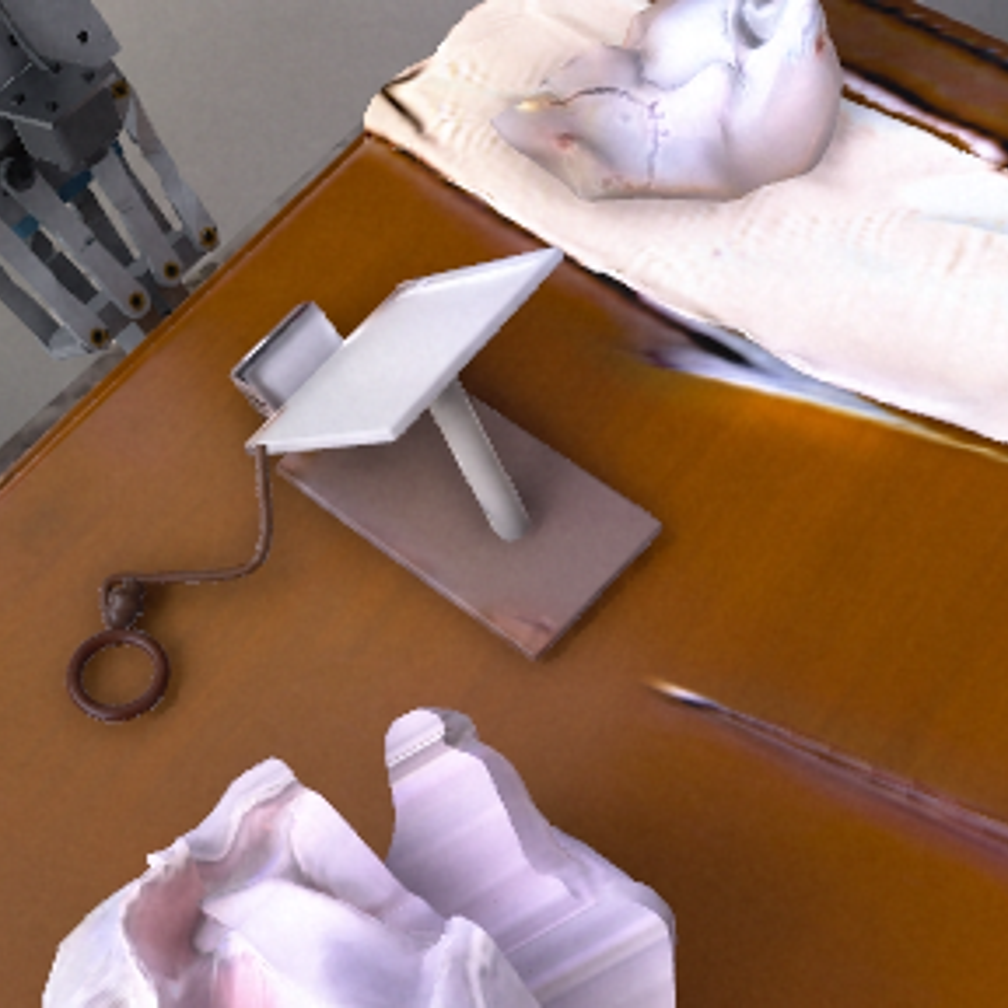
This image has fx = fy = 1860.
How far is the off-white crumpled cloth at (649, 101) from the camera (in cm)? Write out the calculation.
True size ≈ 9.8 cm
Edge pixels: (518, 101), (839, 101)
Size in the image = 839 − 518 = 321 px
Distance = focal length × true size / size in the image = 1860 × 9.8 / 321 = 56.8 cm
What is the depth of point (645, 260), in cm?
56.0
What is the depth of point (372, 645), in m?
0.50
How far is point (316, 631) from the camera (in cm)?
50.1
